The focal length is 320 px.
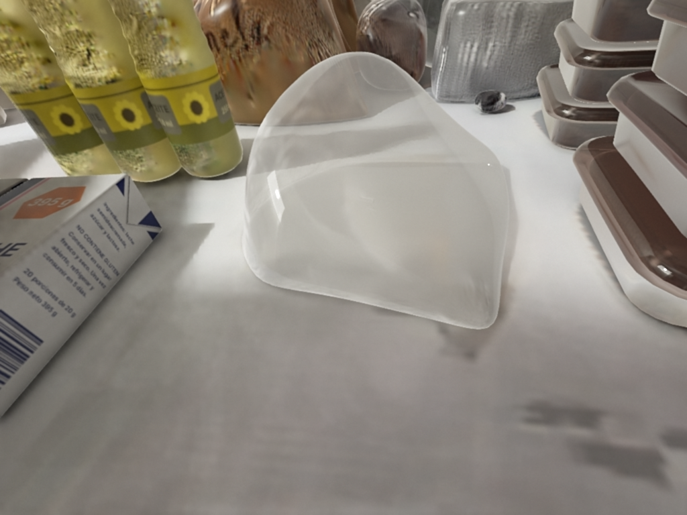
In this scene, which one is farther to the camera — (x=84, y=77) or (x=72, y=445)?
(x=84, y=77)

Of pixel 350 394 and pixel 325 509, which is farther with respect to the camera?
pixel 350 394

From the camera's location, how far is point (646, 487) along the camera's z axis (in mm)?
82

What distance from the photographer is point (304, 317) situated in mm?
134

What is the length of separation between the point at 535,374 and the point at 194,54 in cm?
24.0

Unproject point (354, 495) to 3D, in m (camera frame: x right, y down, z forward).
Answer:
(0.003, 0.066, 0.087)

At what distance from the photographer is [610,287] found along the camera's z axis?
13.0 centimetres

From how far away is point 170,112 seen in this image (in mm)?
204

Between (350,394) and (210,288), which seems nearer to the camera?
(350,394)

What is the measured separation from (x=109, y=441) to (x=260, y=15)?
29.5cm

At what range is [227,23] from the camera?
255mm

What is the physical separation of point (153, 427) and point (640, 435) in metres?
0.151

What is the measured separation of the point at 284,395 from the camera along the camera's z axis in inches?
4.34

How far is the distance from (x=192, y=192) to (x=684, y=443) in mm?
265

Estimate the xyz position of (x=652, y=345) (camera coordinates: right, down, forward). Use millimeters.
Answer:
(107, 31, 110)

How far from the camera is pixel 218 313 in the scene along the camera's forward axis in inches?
5.54

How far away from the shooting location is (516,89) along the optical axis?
290mm

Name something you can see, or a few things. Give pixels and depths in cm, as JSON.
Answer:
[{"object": "oil bottle", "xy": [197, 147], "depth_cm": 21.9}]
